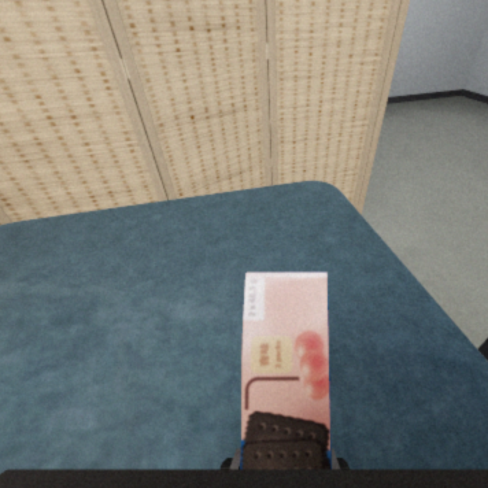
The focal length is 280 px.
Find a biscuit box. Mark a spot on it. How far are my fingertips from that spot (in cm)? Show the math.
Where the fingertips would meet: pixel (284, 467), depth ≈ 17.5 cm
Biscuit box: pixel (278, 314), depth ≈ 16.1 cm
Forward = object depth - fingertip depth = 16.1 - 17.5 = -1.4 cm
Right of the fingertips ≈ -0.3 cm
Down from the fingertips ≈ -10.0 cm
Total distance = sqrt(forward^2 + right^2 + down^2) = sqrt((-1.4)^2 + (-0.3)^2 + (-10.0)^2) = 10.1 cm
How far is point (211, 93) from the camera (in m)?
0.942
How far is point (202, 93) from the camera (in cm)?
92.0
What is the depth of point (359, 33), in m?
1.041
